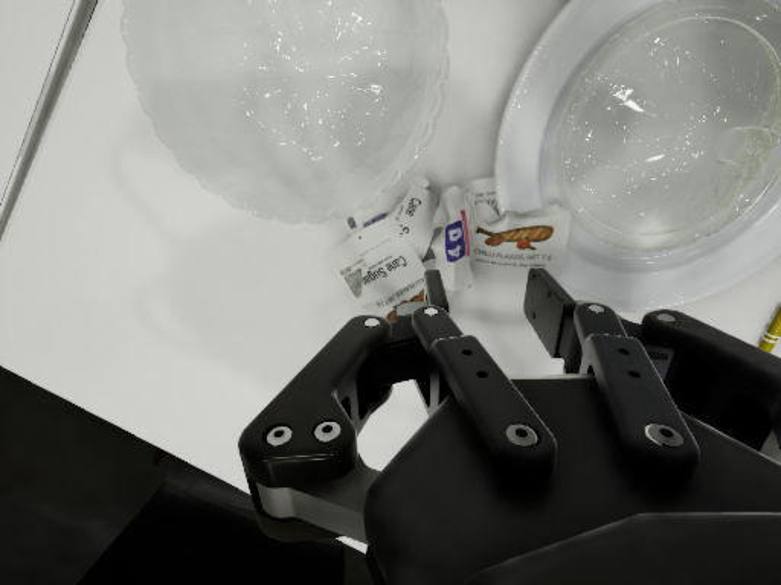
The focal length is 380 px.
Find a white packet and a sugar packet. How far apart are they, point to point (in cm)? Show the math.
White packet: at (449, 264), depth ≈ 20.8 cm
Sugar packet: at (417, 227), depth ≈ 21.4 cm
Difference in the image plane ≈ 2.7 cm
Depth difference = 21.4 − 20.8 = 0.6 cm
Total distance = √(difference in the image plane² + depth difference²) = √(2.7² + 0.6²) = 2.8 cm
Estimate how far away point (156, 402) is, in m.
0.296
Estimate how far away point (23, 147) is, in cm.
21.5
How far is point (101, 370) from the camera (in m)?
0.283
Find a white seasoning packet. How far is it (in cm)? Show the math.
Location: (517, 253)
Edges: (473, 238), (567, 242)
Size in pixels = √((567 − 473)² + (242 − 238)²) = 94 px
True size ≈ 5.3 cm
Depth = focal length × true size ÷ size in pixels = 380 × 5.3 ÷ 94 = 21.4 cm
